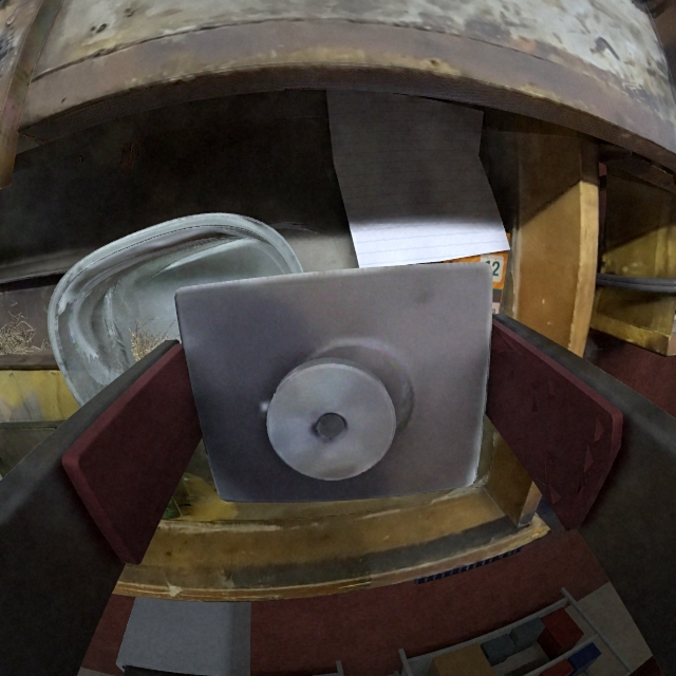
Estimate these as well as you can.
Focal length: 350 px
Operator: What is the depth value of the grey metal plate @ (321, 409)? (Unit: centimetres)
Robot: Looks like 6.5 cm.
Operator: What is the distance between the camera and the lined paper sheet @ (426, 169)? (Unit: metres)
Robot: It's 0.199 m away.
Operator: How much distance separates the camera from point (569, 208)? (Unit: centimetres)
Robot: Estimated at 15.9 cm.
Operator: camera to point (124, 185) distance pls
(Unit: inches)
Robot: Somewhere near 7.3 in.
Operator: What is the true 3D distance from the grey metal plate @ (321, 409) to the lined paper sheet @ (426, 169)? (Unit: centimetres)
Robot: It's about 18.9 cm.
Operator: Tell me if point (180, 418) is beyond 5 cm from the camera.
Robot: yes
